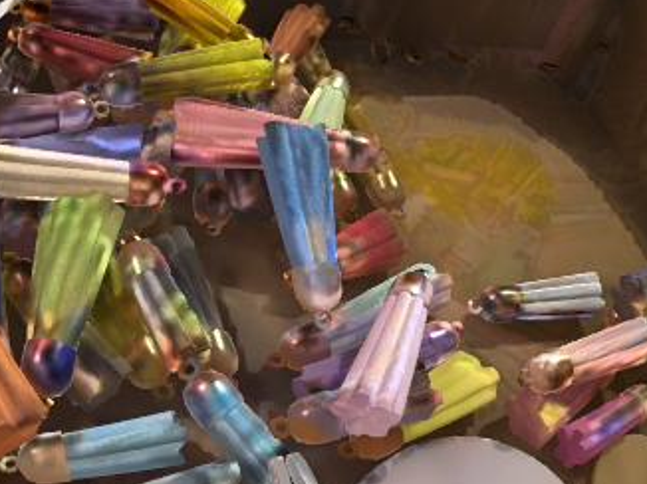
Q: what is distance of pixel x=588, y=407 to the camera
Report lengths in metres. Number only.
A: 0.124
Q: what is distance of pixel x=328, y=88 to the camera
Report lengths in metres. Number only.
A: 0.133
Q: what is distance of pixel x=266, y=284 to the camera
Report lengths in metres. Number only.
A: 0.120
Q: what is distance of pixel x=72, y=78 to the camera
Report lengths in metres. Number only.
A: 0.125
Q: what is distance of pixel x=622, y=110 to the camera
Report lengths in metres. Number only.
A: 0.180
Q: what is distance of pixel x=546, y=42 to the camera
Report lengths in metres. Number only.
A: 0.201
